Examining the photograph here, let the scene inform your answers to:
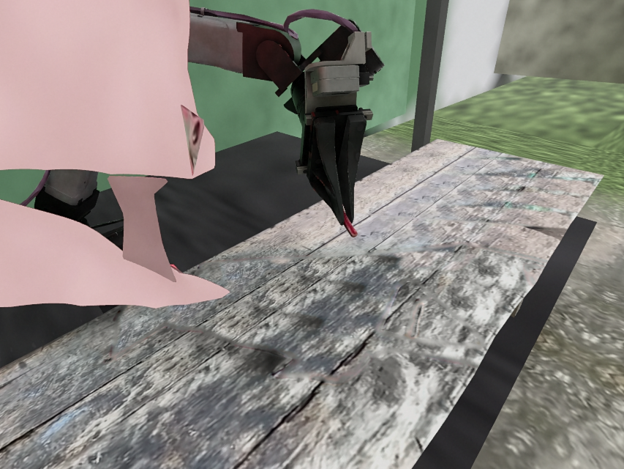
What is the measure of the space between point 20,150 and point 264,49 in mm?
267

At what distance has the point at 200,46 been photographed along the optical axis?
1.396ft

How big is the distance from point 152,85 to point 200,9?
0.749 feet

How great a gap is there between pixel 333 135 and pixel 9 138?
0.281 meters

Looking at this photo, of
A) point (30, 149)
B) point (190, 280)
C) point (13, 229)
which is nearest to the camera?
point (30, 149)

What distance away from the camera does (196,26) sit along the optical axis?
0.415 metres

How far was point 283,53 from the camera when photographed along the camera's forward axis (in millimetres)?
408

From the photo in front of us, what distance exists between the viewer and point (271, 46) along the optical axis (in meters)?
0.405

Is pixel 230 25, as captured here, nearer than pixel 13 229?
No

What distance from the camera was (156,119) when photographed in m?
0.270

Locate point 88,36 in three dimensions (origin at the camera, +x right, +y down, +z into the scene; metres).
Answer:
(-0.164, -0.145, 0.255)

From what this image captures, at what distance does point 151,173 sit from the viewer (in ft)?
0.951

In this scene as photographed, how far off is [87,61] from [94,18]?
30 mm

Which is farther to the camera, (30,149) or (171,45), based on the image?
(30,149)

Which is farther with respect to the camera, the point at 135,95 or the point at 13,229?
the point at 13,229

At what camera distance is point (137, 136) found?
27.6cm

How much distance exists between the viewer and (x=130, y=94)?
26.7cm

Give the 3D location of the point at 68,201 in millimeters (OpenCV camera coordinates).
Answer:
(-405, -54, 580)

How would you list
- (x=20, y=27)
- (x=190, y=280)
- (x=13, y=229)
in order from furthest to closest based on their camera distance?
1. (x=190, y=280)
2. (x=13, y=229)
3. (x=20, y=27)

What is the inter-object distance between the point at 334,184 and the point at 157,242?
19.9 cm

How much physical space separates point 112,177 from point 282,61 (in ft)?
0.795

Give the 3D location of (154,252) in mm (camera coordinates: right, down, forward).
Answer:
(-157, 18, 345)

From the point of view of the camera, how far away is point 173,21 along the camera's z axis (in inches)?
9.78
